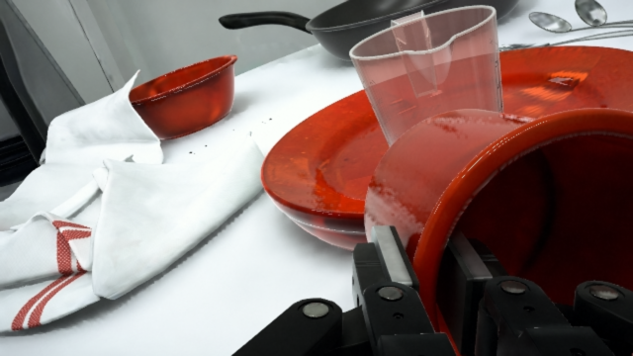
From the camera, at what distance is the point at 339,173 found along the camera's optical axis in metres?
0.383

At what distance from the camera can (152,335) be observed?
30.5 cm

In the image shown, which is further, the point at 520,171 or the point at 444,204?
the point at 520,171

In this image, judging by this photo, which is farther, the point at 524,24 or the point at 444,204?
the point at 524,24

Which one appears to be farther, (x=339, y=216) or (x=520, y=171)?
(x=339, y=216)

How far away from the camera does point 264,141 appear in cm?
55.9

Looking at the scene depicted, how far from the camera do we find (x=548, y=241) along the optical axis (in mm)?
226

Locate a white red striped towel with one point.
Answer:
(166, 209)

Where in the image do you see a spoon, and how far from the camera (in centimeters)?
(554,27), 57.2 centimeters

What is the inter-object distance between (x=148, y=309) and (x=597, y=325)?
0.897 feet

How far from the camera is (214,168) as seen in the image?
19.18 inches

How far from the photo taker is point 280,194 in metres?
0.332

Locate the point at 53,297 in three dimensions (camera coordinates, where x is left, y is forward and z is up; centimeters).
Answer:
(16.8, 35.8, -7.6)

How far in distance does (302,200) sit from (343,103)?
0.571 ft

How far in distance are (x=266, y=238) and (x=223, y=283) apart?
47mm

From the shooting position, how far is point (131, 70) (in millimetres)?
1733

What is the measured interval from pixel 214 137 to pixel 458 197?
0.523 metres

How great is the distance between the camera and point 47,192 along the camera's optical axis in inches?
21.61

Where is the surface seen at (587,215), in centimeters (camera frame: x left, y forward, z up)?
(-9.9, 20.5, -1.4)

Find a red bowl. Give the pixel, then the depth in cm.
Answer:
(192, 106), 65.7 cm
